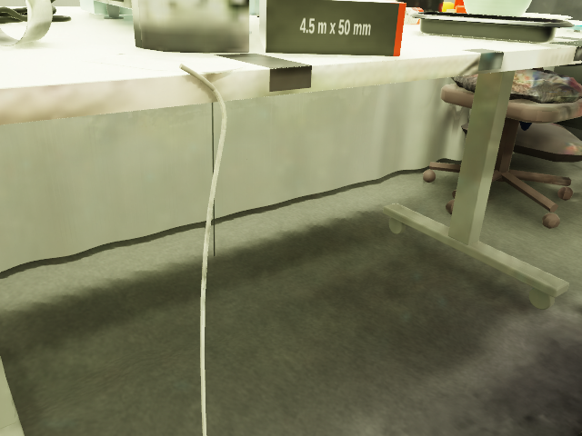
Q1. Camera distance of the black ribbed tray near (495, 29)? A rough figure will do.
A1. about 0.8 m

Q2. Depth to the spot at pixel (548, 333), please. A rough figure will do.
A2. about 1.4 m

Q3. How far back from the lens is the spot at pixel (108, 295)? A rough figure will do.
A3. about 1.5 m

